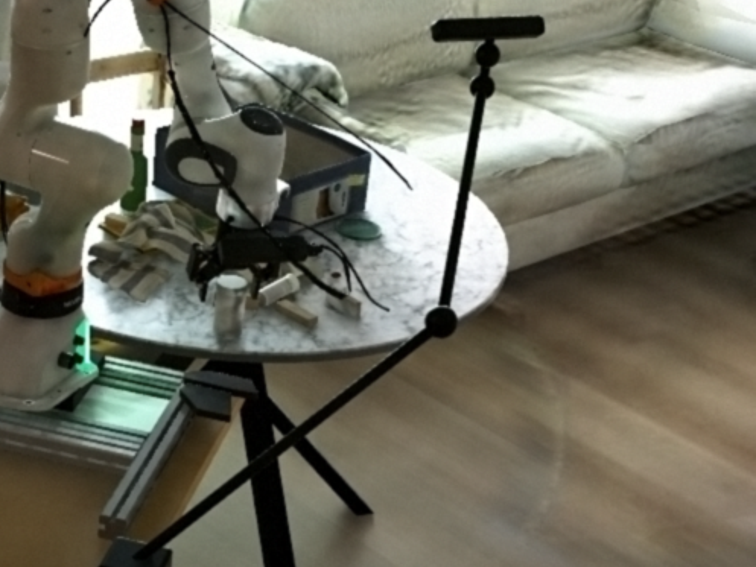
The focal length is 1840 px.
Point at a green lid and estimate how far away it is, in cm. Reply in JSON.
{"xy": [358, 227], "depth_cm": 337.4}
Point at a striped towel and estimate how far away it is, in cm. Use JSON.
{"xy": [184, 233], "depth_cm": 310.8}
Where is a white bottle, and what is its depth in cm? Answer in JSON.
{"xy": [230, 321], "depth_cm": 292.3}
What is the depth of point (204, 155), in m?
2.610
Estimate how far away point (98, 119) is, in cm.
374.1
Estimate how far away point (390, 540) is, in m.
3.789
